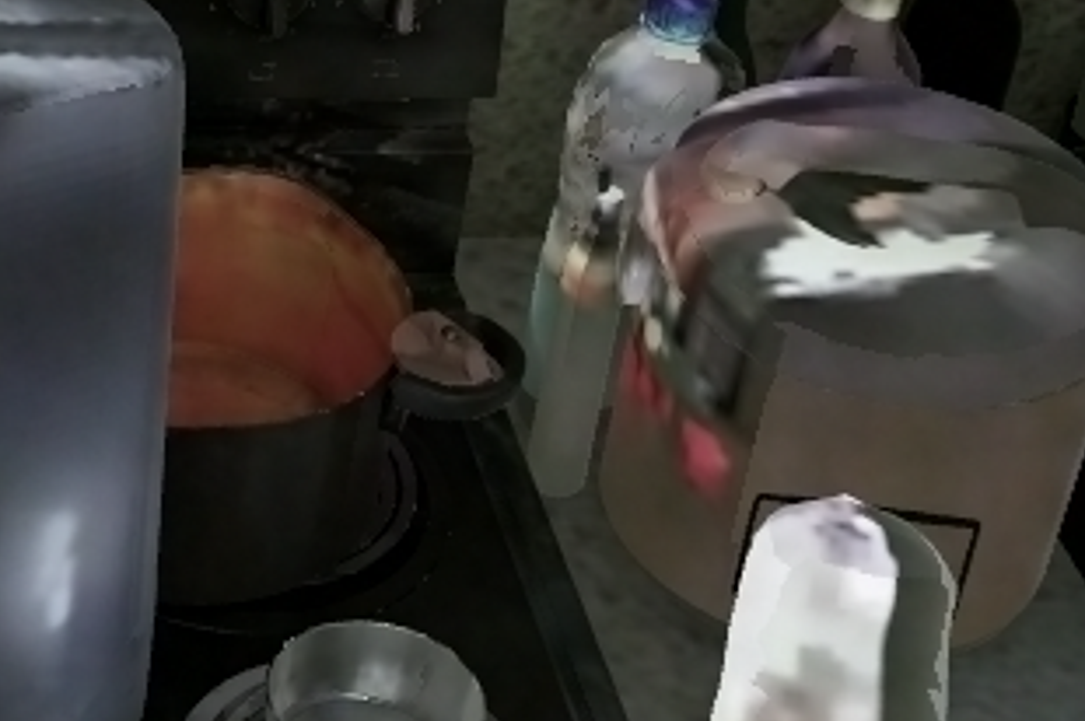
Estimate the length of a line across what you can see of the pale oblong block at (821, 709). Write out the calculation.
Real size ≈ 11.3 cm
Endpoints: (714, 703), (944, 716)
Size in the image = √((944 - 714)² + (716 - 703)²) = 230 px
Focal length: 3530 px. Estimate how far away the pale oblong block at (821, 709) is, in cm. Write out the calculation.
Depth = focal length · real size / size in the image = 3530 · 11.3 / 230 = 173.4 cm
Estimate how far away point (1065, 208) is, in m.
1.891
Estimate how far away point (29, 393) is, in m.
1.615
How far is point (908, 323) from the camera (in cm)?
183.0
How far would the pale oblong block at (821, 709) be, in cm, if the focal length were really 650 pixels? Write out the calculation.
Depth = focal length · real size / size in the image = 650 · 11.3 / 230 = 31.9 cm
